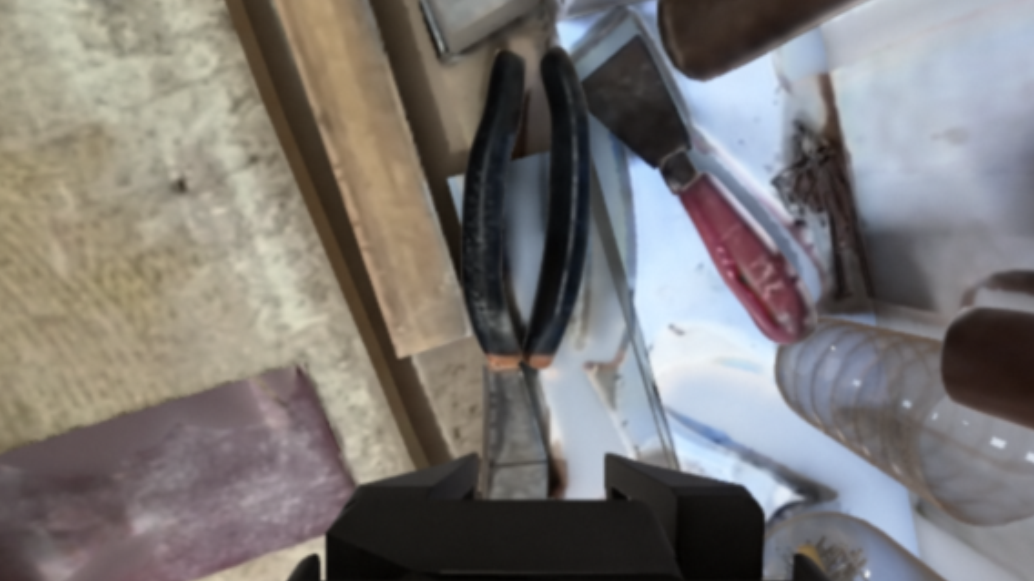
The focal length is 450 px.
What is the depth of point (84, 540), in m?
0.205
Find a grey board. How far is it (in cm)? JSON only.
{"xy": [483, 4], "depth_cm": 21.5}
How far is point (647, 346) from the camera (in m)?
0.244
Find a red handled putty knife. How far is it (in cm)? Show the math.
Position in the image: (658, 130)
Opposite edges: (607, 60), (792, 342)
Apparent span = sqrt((792 - 607)**2 + (342 - 60)**2) = 337 px
True span ~ 17.1 cm
Distance = focal length * true span / apparent span = 450 * 17.1 / 337 = 22.8 cm
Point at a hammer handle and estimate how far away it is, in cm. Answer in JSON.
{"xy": [1005, 361], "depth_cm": 12.5}
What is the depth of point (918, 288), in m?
0.230
